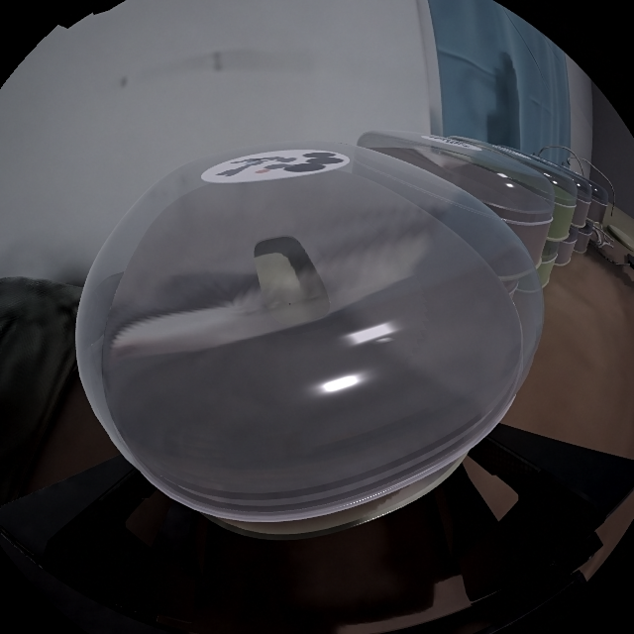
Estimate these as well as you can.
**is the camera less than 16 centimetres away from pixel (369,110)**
no

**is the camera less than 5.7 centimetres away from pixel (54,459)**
no

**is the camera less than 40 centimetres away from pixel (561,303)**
yes

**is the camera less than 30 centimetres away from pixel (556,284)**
yes

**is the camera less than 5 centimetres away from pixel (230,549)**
no

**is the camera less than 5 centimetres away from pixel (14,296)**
no

